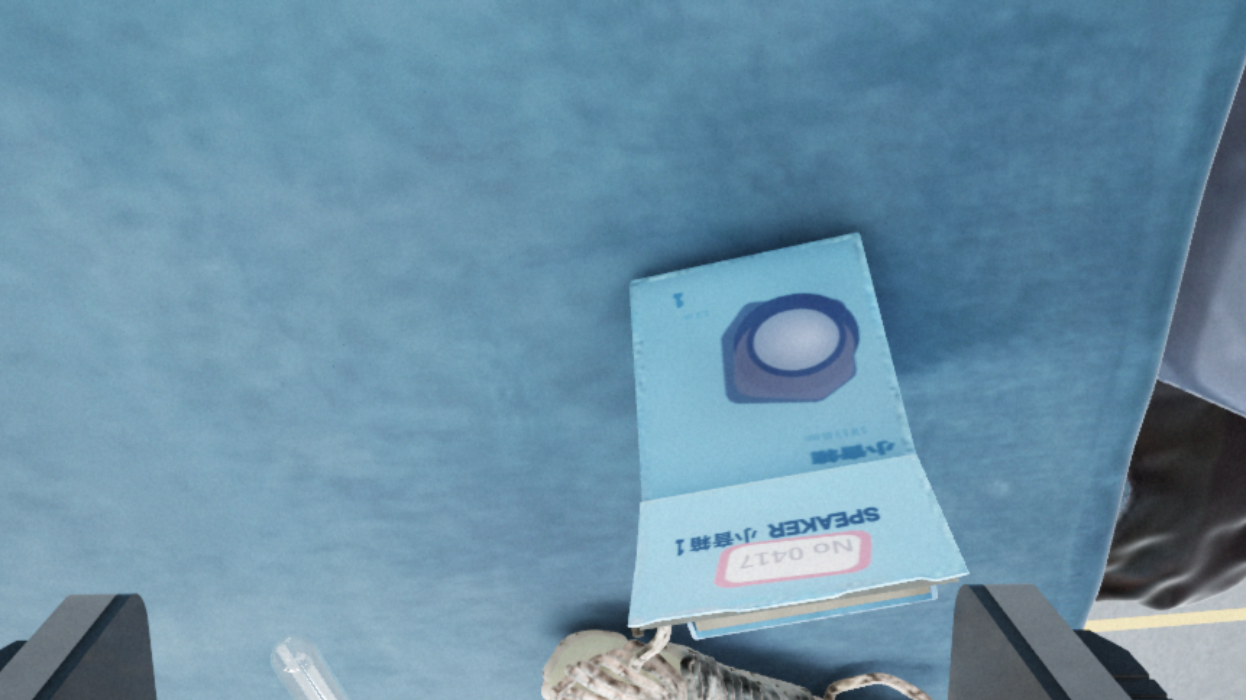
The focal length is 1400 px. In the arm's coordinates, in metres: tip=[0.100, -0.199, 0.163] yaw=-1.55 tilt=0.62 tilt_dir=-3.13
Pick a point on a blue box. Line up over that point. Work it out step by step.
Blue box: pixel (776, 339)
Where the gripper would land: above the image
Offset right in the image ≈ 0.058 m
Offset up in the image ≈ -0.150 m
Image right, in the arm's axes = (cos(yaw), sin(yaw)) = (cos(-1.55), sin(-1.55)) = (0.021, -1.000)
Image up, in the arm's axes = (-sin(yaw), cos(yaw)) = (1.000, 0.021)
Move = offset right * image right + offset up * image up = 0.058 * (0.021, -1.000) + (-0.150) * (1.000, 0.021) = (-0.149, -0.061) m
New position = tip + move = (0.100, -0.199) + (-0.149, -0.061) = (-0.049, -0.260) m
Distance to move = sqrt((-0.149)^2 + (-0.061)^2) = 0.161 m
Already lined up (within 0.02 m)? 0.161 >= 0.02, so no
